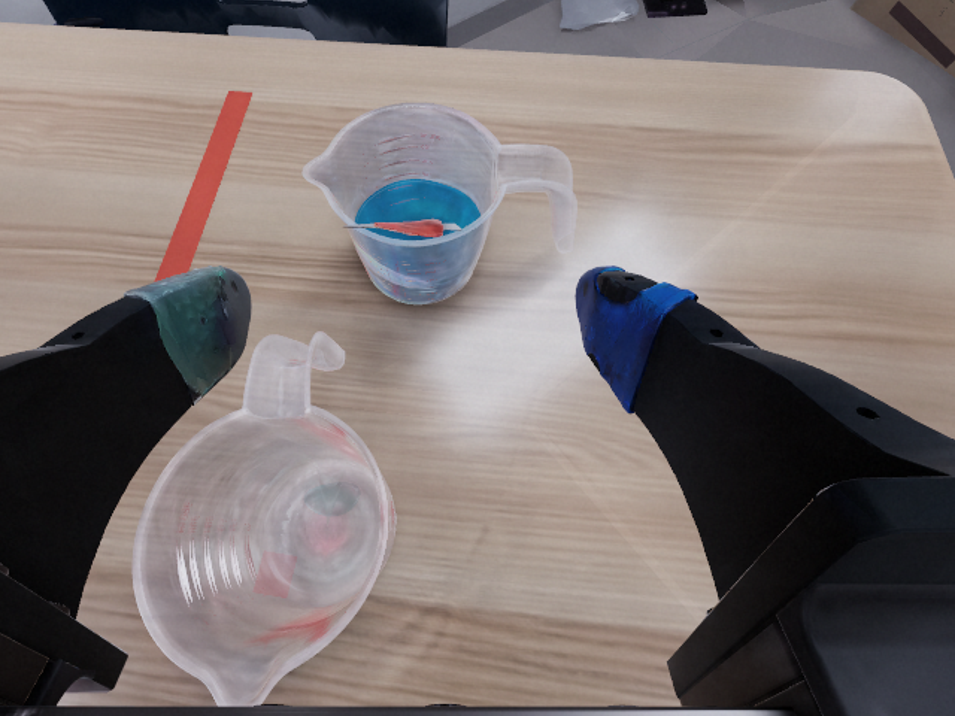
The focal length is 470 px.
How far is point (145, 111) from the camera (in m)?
0.370
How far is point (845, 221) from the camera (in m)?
0.322
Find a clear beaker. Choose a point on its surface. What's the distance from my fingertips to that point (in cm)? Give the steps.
Where the fingertips would meet: at (413, 268), depth ≈ 12.5 cm
Clear beaker: at (423, 155), depth ≈ 28.5 cm
Ahead = object depth - fingertip depth = 28.5 - 12.5 = 16.0 cm
Right of the fingertips ≈ -0.7 cm
Down from the fingertips ≈ -8.3 cm
Distance = sqrt(ahead^2 + right^2 + down^2) = sqrt(16.0^2 + (-0.7)^2 + (-8.3)^2) = 18.0 cm
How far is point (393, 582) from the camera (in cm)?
24.2
